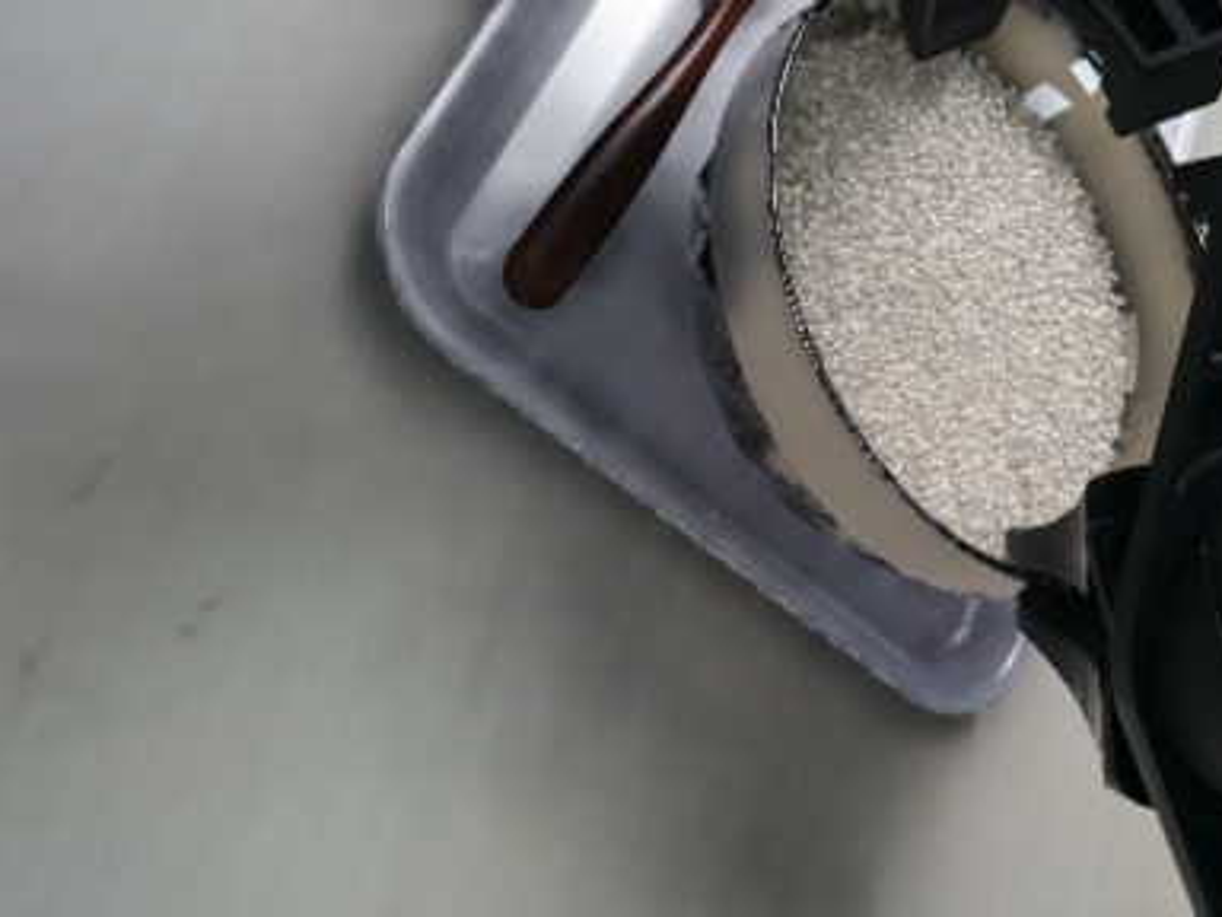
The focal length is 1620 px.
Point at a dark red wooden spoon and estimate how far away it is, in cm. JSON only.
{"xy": [542, 281], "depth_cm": 34.5}
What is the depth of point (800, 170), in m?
0.34
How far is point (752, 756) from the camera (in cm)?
36.3
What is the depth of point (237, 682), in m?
0.30
